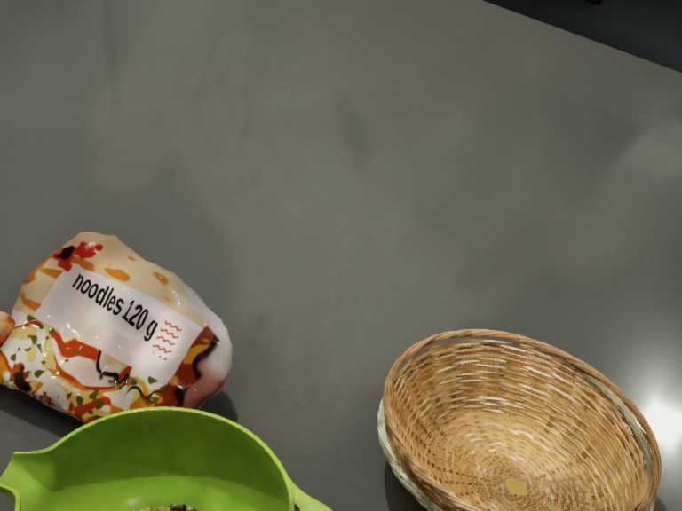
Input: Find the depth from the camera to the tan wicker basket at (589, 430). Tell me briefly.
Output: Around 157 cm.
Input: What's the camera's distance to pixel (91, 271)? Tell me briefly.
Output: Around 165 cm.
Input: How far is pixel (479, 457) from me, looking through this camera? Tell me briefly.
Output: Estimated at 159 cm.
